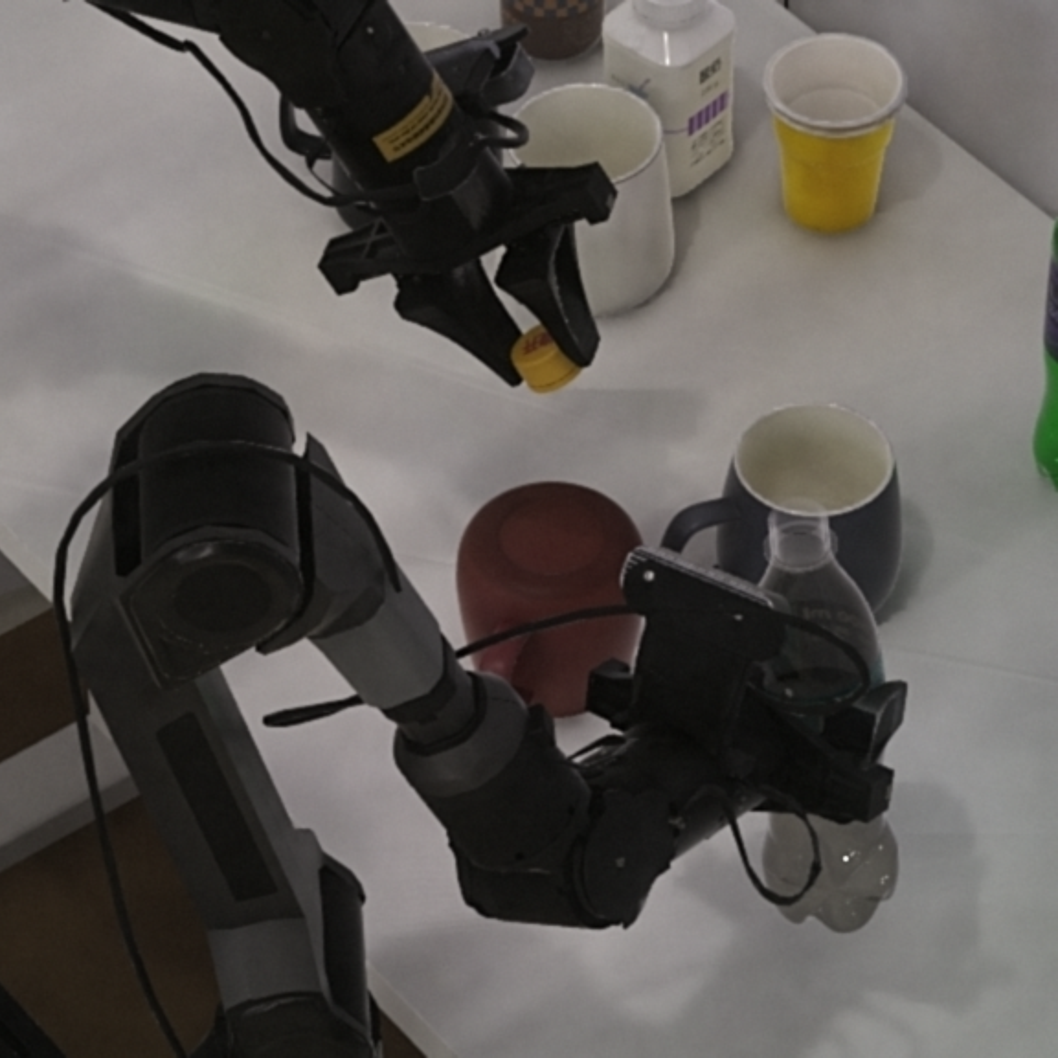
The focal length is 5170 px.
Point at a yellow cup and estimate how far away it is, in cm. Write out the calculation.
Pixel: (869, 87)
Edges: (764, 82), (906, 82)
Size in the image = 906 - 764 = 142 px
Physical size ≈ 7.5 cm
Distance = focal length * physical size / size in the image = 5170 * 7.5 / 142 = 273.1 cm
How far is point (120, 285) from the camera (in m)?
2.746
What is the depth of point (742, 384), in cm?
267.9
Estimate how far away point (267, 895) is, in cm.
212.0
